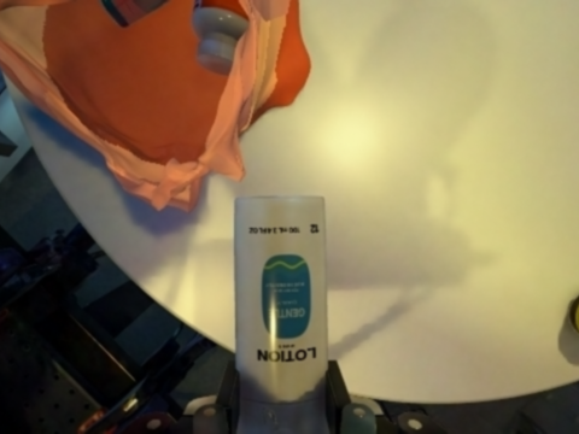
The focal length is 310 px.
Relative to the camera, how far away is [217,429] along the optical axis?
0.346 ft

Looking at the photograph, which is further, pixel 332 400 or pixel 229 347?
pixel 229 347

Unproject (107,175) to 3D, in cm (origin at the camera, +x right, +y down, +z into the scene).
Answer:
(-17.6, -4.0, 29.6)

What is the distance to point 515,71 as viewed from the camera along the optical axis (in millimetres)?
318

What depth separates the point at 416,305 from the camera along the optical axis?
12.71 inches

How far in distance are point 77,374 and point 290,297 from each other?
38.8cm

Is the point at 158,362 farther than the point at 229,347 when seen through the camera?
Yes

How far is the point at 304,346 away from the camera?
14.4 cm

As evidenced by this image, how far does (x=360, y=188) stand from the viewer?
31.3cm

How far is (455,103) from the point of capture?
1.034ft

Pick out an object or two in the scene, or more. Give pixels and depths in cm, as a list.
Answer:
- small white bottle (296, 314): 14.2 cm

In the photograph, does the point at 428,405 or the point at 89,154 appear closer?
the point at 89,154

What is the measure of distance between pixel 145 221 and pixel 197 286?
0.081 meters

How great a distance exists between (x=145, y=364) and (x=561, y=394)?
5.970 ft

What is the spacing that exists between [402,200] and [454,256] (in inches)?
3.07

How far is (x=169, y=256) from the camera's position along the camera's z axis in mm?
304

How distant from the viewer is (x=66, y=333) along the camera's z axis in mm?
378

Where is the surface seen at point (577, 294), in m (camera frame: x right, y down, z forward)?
(0.295, 0.080, 0.333)
